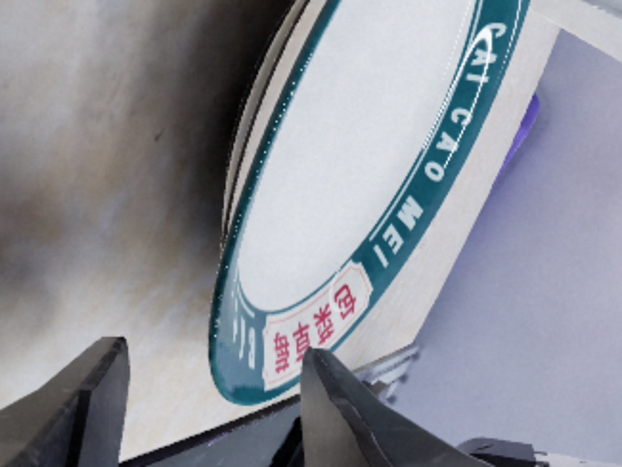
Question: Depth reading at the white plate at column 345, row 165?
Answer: 21.9 cm.

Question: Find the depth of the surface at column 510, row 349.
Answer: 77.5 cm.

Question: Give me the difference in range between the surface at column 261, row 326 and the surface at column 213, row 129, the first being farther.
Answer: 3.8 cm.

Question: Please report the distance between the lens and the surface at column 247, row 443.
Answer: 34.3 cm.

